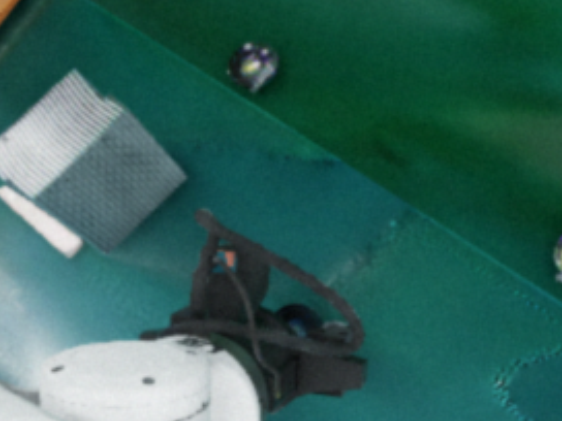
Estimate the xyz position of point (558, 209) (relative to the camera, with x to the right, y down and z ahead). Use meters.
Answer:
(0.205, -0.001, 0.683)

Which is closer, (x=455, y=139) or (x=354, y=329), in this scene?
(x=354, y=329)

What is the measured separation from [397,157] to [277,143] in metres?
0.100

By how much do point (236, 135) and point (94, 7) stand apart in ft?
0.658

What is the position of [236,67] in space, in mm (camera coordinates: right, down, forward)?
(-37, -120, 795)

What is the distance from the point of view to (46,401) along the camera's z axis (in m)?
0.414

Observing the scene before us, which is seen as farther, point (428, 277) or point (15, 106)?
point (15, 106)

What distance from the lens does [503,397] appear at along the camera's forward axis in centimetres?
64.1

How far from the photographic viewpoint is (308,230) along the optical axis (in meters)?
0.729

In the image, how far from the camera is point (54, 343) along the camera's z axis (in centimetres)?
74.7

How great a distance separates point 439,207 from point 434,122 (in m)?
0.072

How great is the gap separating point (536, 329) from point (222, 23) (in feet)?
1.242

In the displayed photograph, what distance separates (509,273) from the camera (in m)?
0.674

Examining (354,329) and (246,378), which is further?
(354,329)

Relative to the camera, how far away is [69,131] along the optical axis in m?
0.674

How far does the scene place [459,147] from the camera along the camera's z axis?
723 mm

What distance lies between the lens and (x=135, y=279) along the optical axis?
2.463ft

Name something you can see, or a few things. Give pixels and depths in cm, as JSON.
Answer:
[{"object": "finned block", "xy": [100, 157], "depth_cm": 67.9}]
